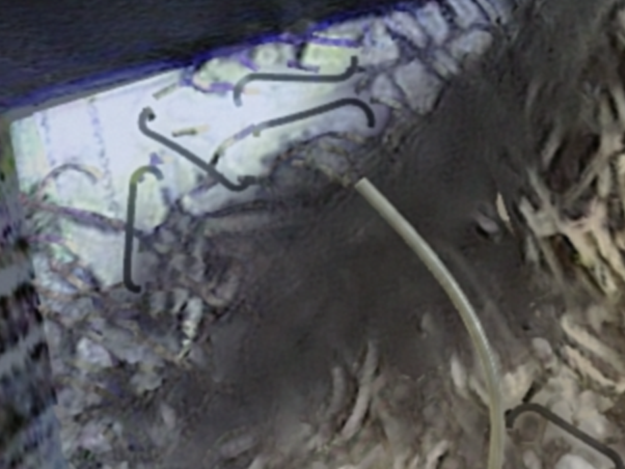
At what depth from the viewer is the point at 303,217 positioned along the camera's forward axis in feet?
0.49

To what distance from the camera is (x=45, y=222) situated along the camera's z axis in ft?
0.54

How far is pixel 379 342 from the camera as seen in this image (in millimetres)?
142

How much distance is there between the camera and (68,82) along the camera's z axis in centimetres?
15.9
